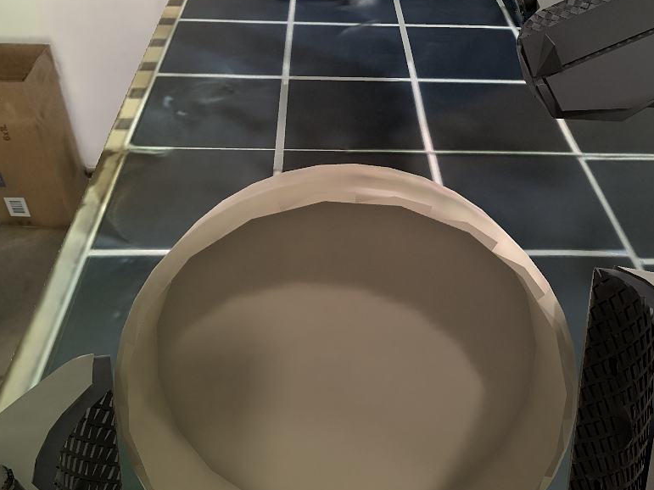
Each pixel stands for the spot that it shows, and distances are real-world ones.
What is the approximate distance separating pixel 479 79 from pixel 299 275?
42.7 cm

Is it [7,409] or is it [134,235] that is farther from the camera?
[134,235]

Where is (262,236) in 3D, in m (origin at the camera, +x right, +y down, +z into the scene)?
(-0.011, -0.001, 0.107)

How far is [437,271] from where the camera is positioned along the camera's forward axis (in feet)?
0.356

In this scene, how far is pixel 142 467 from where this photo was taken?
0.337ft

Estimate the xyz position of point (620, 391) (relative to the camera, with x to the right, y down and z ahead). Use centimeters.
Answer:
(3.6, 1.8, 8.0)

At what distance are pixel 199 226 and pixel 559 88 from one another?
0.134m

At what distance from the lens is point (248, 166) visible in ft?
1.333

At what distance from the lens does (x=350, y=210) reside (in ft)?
0.346

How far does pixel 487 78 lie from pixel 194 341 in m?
0.436

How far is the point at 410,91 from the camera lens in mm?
480

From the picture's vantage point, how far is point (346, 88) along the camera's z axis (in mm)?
481

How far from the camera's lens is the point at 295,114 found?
453 millimetres

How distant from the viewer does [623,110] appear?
0.182m

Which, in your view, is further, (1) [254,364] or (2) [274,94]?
(2) [274,94]

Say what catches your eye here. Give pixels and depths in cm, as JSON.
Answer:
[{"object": "cardboard box", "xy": [19, 139], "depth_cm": 162.9}]

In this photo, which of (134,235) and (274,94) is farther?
(274,94)

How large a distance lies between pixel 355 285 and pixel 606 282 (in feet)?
0.136
